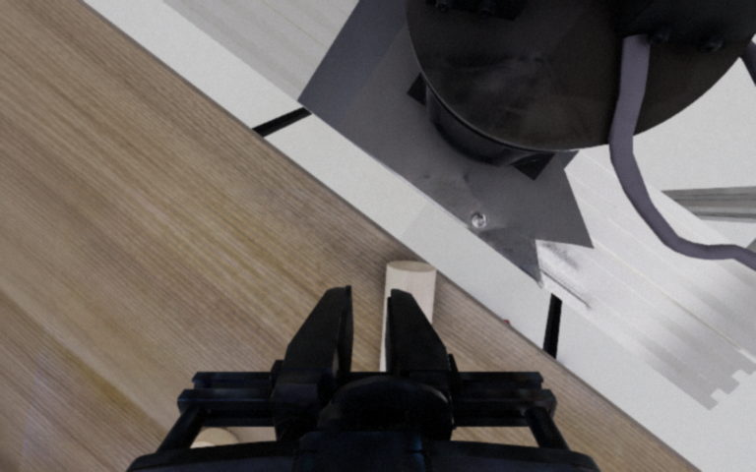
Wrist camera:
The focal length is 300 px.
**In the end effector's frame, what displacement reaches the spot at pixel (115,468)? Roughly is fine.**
Left by 22 cm, down by 20 cm, forward by 7 cm.

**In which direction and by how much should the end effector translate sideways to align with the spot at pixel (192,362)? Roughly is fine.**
Left by 14 cm.

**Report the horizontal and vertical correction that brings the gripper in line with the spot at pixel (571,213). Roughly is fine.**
Right by 11 cm, up by 3 cm.

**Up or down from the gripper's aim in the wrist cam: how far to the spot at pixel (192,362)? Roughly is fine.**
Down by 10 cm.

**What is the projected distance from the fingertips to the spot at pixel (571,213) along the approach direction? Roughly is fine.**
5 cm.

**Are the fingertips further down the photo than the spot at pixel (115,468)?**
No.

